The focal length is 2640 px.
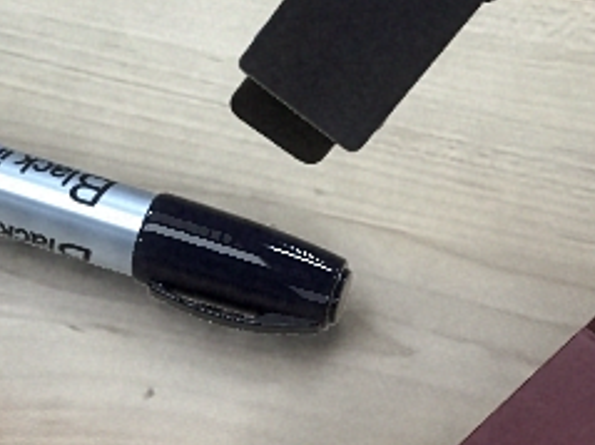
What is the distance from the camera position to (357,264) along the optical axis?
25.61 inches

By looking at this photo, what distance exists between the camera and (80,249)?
2.083 ft

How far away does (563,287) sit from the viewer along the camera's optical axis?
2.128 ft

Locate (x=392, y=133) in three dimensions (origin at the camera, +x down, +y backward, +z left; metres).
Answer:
(-0.023, -0.674, -0.024)

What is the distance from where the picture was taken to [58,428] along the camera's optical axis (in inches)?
24.48

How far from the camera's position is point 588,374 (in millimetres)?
587

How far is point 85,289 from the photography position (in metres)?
0.64

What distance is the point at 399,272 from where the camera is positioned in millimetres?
650

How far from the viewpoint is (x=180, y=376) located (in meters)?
0.63

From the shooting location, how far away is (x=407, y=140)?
67.3 cm

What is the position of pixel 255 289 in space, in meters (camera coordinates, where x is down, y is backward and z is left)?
(0.016, -0.624, 0.010)

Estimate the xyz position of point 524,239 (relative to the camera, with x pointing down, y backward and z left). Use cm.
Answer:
(0.4, -65.6, -5.6)
